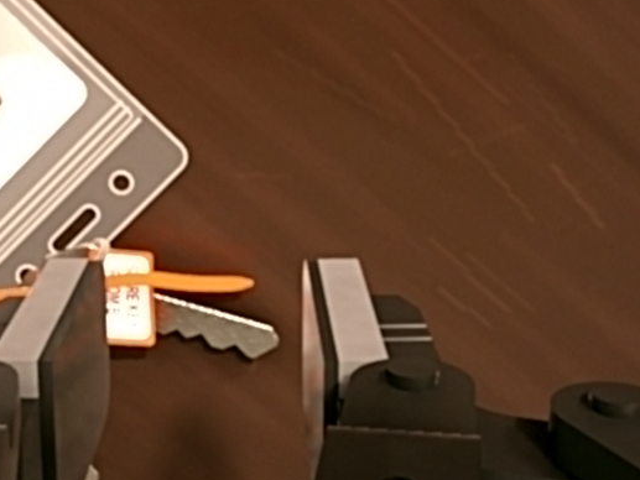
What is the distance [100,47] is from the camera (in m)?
0.270

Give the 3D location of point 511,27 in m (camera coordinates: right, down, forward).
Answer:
(0.042, -0.046, 0.273)

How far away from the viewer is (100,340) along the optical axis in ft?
0.525

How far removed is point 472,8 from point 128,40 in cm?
7.5

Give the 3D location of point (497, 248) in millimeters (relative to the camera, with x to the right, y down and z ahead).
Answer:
(40, 2, 288)

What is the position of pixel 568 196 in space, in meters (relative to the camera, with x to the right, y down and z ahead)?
(0.056, -0.010, 0.285)

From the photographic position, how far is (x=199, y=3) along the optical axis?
0.268 m

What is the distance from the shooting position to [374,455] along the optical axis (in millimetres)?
96

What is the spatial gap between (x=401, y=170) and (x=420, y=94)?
0.058 feet

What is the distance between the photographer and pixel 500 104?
0.278 meters

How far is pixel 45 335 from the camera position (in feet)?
0.439

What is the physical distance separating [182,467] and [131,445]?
0.043 ft

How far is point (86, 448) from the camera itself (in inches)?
5.89

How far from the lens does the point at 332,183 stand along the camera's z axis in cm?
28.2

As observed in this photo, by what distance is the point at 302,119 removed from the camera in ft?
0.909

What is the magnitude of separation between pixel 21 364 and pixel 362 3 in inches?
6.34

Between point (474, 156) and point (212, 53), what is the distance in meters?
0.063
